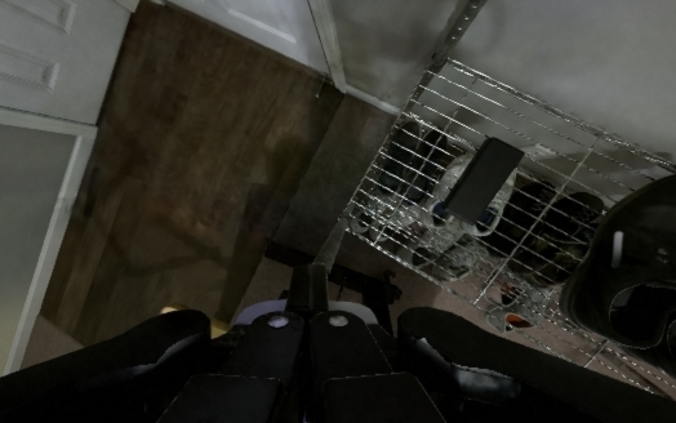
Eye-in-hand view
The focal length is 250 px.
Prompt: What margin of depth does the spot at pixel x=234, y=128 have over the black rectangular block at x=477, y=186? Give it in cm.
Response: ~65.3 centimeters

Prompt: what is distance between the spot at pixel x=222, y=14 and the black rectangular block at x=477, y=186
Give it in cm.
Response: ~109.7 centimeters

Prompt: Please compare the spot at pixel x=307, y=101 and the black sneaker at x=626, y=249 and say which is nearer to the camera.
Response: the black sneaker at x=626, y=249

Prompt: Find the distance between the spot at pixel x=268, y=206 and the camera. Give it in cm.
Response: ~119.4 centimeters

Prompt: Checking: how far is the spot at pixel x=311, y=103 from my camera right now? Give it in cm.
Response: ~111.2 centimeters

